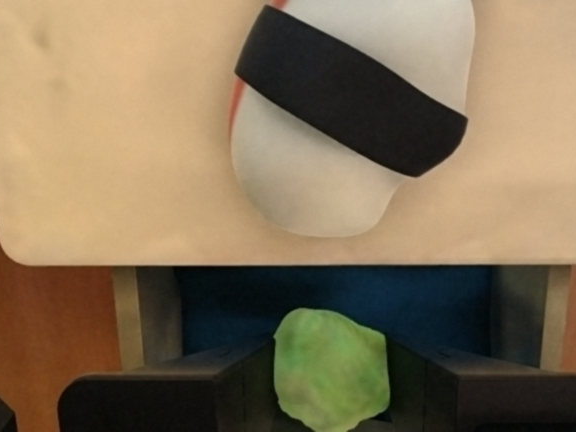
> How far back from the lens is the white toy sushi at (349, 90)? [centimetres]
10.7 centimetres, roughly.
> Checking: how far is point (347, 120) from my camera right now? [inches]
The depth is 4.2 inches.
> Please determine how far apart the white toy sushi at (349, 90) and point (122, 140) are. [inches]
Just about 2.5 inches.
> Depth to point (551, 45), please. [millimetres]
Looks like 142 millimetres.
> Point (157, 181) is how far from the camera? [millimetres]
It's 154 millimetres away.
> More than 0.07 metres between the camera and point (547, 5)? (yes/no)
yes
